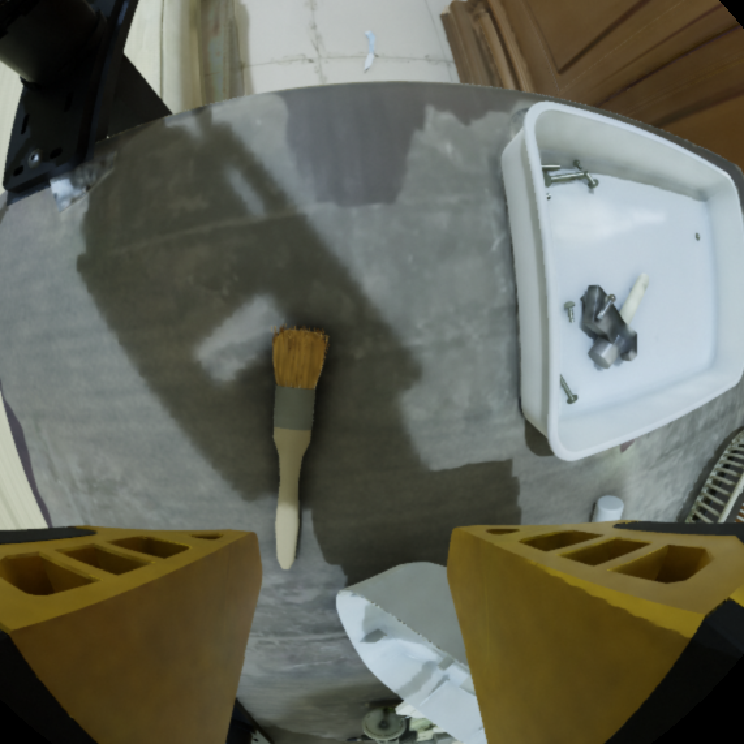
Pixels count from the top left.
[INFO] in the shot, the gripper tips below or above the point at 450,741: above
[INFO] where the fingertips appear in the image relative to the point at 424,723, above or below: above
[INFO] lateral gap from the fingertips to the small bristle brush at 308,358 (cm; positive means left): 2.0
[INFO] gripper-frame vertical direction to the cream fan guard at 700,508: down
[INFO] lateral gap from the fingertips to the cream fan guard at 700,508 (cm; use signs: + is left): -37.8
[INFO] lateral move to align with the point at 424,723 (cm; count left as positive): -6.0
